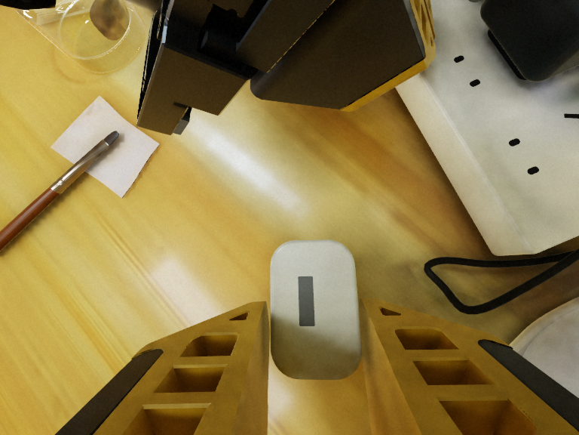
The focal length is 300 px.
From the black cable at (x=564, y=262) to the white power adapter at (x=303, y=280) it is 11 centimeters.
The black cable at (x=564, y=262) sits 12 centimeters from the camera.
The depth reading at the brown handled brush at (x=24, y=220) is 16 centimeters.
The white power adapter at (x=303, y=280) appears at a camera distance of 8 centimeters.
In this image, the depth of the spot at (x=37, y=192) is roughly 17 centimeters.
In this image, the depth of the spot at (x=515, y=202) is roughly 11 centimeters.
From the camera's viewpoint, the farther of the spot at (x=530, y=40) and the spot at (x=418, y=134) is the spot at (x=418, y=134).
